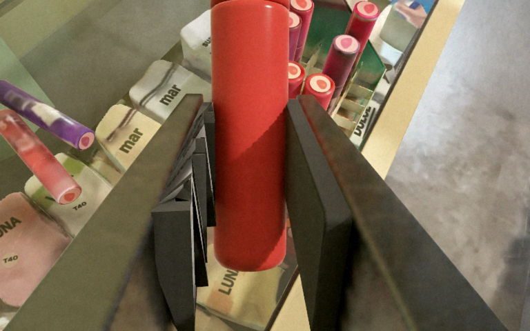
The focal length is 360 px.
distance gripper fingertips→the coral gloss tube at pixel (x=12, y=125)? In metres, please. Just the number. 0.239
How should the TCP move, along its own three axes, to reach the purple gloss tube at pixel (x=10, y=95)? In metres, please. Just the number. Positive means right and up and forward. -0.173, -0.038, 0.186
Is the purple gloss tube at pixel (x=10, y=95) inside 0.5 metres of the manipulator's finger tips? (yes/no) Yes
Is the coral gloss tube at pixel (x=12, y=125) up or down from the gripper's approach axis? down
